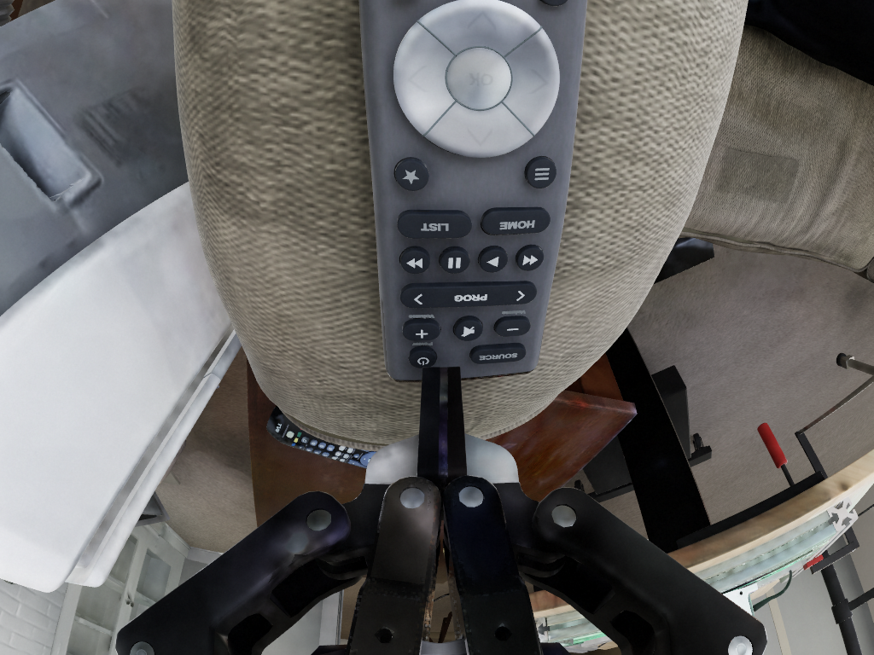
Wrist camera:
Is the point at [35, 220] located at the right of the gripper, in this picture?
no

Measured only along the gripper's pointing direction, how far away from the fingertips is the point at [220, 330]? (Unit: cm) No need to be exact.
12

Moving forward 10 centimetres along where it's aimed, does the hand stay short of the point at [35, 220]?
no

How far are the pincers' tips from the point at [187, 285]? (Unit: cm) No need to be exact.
20

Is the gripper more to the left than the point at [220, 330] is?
no

